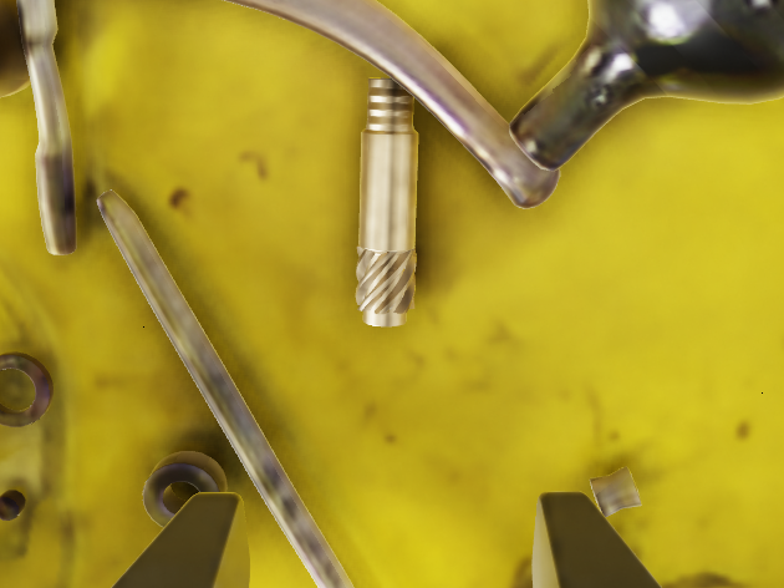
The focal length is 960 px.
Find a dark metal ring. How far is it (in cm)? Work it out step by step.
Position in the image: (166, 472)
Endpoints: (143, 504), (216, 462)
Size in the image = sqrt((216 - 143)**2 + (504 - 462)**2) = 84 px
Actual size ~ 1.2 cm
Depth = focal length * actual size / size in the image = 960 * 1.2 / 84 = 13.7 cm
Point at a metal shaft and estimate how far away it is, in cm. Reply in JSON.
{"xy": [199, 350], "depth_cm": 13.3}
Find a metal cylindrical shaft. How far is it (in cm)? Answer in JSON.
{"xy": [396, 167], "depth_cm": 12.5}
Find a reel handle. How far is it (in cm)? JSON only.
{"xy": [770, 9], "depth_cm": 9.6}
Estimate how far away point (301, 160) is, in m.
0.134
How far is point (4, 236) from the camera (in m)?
0.137
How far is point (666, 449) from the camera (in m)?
0.141
